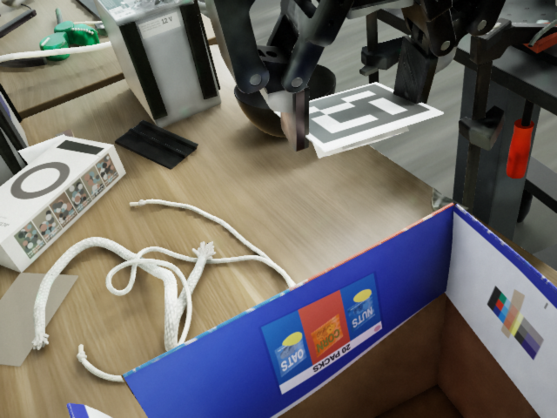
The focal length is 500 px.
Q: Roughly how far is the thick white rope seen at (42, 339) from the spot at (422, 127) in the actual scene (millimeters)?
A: 1540 mm
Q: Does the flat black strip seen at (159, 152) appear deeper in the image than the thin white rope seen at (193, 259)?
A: Yep
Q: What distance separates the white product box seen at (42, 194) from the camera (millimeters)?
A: 724 mm
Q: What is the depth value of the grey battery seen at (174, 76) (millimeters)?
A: 880 mm
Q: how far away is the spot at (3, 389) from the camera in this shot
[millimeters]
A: 558 mm
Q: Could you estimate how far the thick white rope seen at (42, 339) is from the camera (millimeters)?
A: 584 mm
